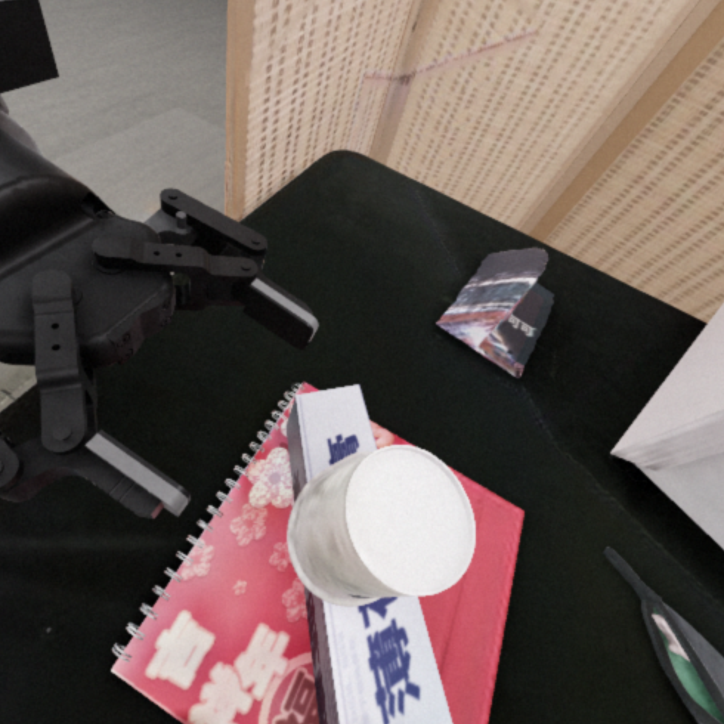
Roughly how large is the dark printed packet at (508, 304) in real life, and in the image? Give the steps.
Physical size ≈ 12.3 cm
Opposite edges: (476, 351), (545, 251)
Size in pixels = √((545 − 476)² + (351 − 251)²) = 121 px
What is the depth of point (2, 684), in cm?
19.2
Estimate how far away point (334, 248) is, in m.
0.432
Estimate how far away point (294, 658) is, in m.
0.213
